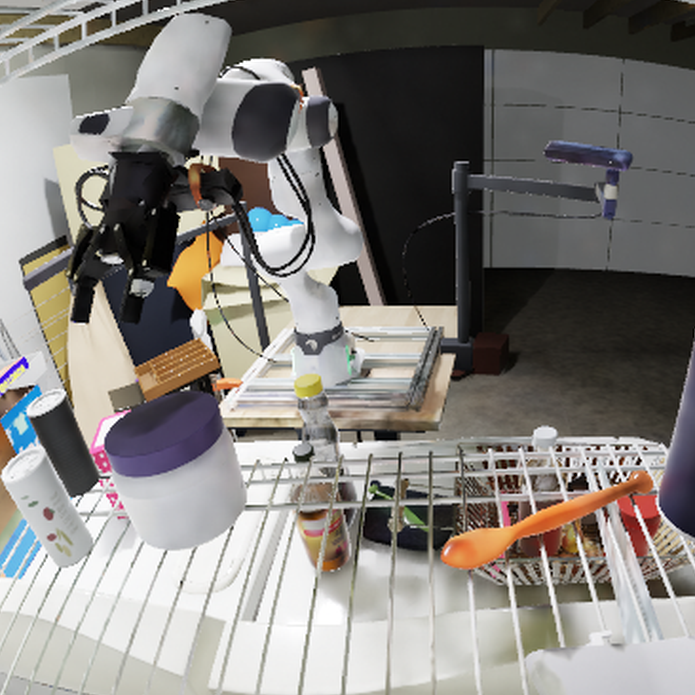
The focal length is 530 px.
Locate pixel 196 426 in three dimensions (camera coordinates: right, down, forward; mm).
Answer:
(-103, 48, 351)

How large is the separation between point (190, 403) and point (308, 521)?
0.35 m

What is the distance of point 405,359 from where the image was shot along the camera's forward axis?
56.51 inches

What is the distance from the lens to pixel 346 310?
6.337ft

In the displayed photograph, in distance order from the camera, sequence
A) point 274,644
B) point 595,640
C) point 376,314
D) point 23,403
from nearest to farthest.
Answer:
point 595,640 < point 274,644 < point 23,403 < point 376,314

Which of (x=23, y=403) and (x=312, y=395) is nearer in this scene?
(x=312, y=395)

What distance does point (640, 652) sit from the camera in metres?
0.20

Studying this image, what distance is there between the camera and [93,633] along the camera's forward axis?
1.722 feet

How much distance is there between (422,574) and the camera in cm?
68.5

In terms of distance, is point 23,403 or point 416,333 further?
point 416,333

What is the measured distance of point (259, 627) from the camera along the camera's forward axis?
562mm

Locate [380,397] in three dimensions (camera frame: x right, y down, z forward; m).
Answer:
(0.079, 0.119, 1.265)

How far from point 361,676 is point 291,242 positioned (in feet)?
3.01

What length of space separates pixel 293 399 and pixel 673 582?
0.96 m

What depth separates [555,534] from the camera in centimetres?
64.4

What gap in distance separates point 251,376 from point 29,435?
0.68 metres

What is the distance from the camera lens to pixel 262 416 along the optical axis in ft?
4.38
